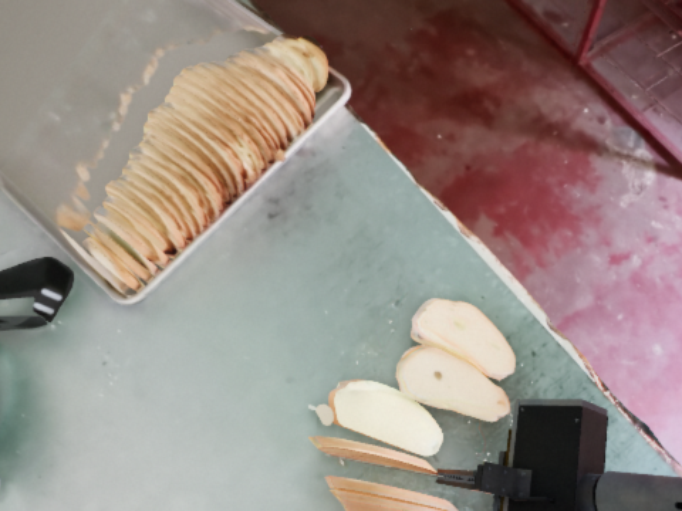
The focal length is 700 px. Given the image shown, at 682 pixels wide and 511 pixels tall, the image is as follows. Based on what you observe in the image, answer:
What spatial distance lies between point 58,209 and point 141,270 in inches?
7.27

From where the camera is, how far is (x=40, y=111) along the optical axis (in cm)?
103.7

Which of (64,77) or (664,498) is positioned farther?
(64,77)

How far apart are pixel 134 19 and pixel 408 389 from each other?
28.13 inches

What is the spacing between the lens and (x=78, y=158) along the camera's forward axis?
99.6cm

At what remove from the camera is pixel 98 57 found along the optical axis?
1.066 m

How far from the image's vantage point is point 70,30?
3.589ft

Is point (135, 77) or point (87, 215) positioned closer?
point (87, 215)

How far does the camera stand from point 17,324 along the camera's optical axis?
2.908ft

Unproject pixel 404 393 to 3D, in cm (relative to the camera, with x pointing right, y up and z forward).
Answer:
(7.3, -15.9, 80.1)

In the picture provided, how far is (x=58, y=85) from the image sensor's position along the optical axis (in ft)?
3.453

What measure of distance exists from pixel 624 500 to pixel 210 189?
59.4cm

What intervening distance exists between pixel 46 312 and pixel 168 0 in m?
0.521

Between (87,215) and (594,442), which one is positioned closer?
(594,442)

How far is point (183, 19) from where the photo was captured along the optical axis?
3.533 ft

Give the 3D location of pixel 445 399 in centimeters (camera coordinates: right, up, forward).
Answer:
(11.8, -16.3, 78.4)

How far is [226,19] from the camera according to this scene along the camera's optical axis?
3.502 feet

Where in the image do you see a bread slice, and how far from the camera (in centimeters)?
(364,452), 73.0 centimeters
